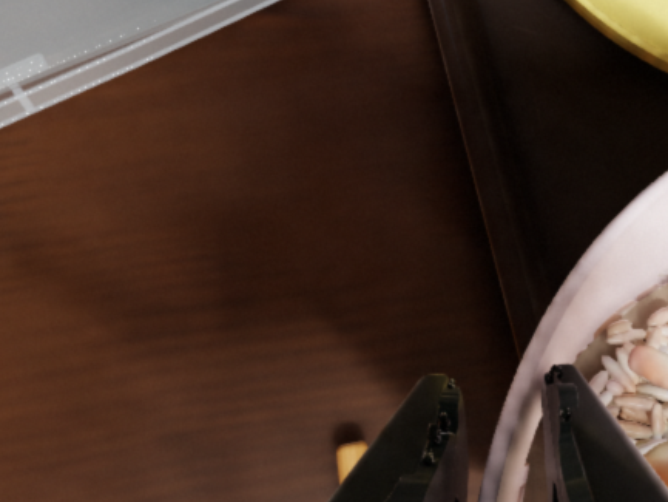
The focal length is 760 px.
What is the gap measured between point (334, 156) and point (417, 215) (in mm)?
27

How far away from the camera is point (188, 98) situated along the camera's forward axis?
21.2 centimetres

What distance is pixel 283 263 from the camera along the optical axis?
20.2 centimetres

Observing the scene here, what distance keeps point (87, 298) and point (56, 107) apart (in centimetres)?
5.1

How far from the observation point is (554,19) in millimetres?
205

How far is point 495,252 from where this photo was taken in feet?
0.59

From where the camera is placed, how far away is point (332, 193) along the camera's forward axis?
0.20 m

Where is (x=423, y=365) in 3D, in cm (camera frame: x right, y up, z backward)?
(2.3, -2.8, -19.5)

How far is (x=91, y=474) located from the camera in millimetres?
196

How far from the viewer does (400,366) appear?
0.20 meters

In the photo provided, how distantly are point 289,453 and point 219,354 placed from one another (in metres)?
0.03

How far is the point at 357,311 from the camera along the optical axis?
19.8cm

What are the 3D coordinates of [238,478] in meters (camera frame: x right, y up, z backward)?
(-0.020, -0.050, -0.194)

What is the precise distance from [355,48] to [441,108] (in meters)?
0.03

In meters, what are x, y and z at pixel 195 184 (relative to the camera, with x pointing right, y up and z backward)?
(-0.034, 0.018, -0.207)

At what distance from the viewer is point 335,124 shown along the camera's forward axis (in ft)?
0.68

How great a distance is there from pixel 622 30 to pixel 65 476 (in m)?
0.17
